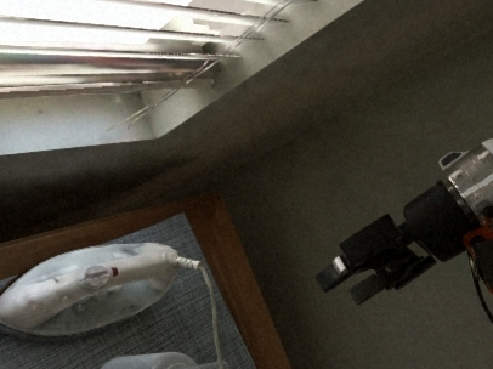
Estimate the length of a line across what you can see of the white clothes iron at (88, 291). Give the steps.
True span ≈ 11.3 cm
Edge pixels: (77, 250), (99, 330)
Span in the image = √((99 - 77)² + (330 - 250)²) = 83 px
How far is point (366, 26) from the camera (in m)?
0.720
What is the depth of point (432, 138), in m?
1.112
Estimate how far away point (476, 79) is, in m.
1.042
